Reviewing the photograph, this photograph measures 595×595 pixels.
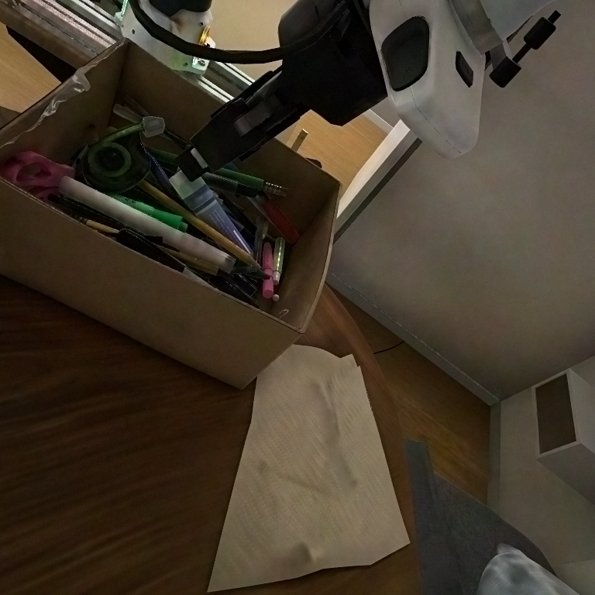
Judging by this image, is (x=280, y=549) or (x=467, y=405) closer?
(x=280, y=549)

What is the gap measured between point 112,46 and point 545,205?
1523mm

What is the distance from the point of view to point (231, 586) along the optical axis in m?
0.290

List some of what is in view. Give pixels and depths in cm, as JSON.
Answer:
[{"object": "white paint marker", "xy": [132, 218], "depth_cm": 34.2}, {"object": "brown paper", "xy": [308, 414], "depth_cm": 39.1}, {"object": "yellow pencil", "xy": [179, 211], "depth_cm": 37.5}, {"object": "scissors", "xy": [50, 175], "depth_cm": 32.0}, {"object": "green correction roller", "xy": [111, 163], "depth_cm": 35.7}, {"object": "green pencil", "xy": [225, 173], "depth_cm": 40.2}]

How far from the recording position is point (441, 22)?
19.7 cm

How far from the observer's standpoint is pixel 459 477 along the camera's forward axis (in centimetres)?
173.5

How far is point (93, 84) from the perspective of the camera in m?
0.355

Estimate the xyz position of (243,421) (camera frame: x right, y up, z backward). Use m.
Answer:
(-0.045, -0.103, -0.359)

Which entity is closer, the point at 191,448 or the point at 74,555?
the point at 74,555

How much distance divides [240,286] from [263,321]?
0.095m

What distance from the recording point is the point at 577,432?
1200mm

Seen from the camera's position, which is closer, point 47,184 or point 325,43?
point 325,43

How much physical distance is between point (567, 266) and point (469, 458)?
0.868 m

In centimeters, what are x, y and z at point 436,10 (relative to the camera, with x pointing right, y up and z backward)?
(6.2, 12.9, -19.4)

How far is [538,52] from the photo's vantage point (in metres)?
1.259

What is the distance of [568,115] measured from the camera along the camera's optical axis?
1324 mm

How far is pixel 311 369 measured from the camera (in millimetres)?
417

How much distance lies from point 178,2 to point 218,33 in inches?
17.25
